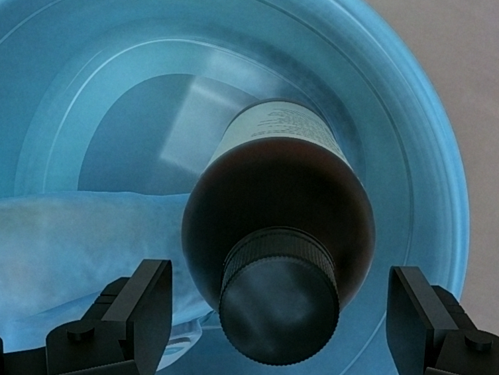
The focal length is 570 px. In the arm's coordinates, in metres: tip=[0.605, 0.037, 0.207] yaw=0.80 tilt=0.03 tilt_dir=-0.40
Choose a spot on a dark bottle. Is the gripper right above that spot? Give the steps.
Dark bottle: at (291, 170)
Spot straight below the gripper: (278, 157)
Offset right in the picture ≈ 0.003 m
Offset up in the picture ≈ 0.030 m, ignoring height (the point only appears below the landing spot because of the viewpoint)
Picture right, in the arm's axes = (cos(yaw), sin(yaw)) = (cos(0.80), sin(0.80)) = (0.697, 0.717)
Picture up, in the arm's axes = (-sin(yaw), cos(yaw)) = (-0.717, 0.697)
Move = offset right × picture right + offset up × picture up = 0.003 × (0.697, 0.717) + 0.030 × (-0.717, 0.697) = (-0.019, 0.023) m
New position = tip + move = (0.605, 0.037) + (-0.019, 0.023) = (0.586, 0.060) m
Distance to move = √((-0.019)² + 0.023²) = 0.030 m
Lined up (within 0.02 m)? 0.030 ≥ 0.02, so no
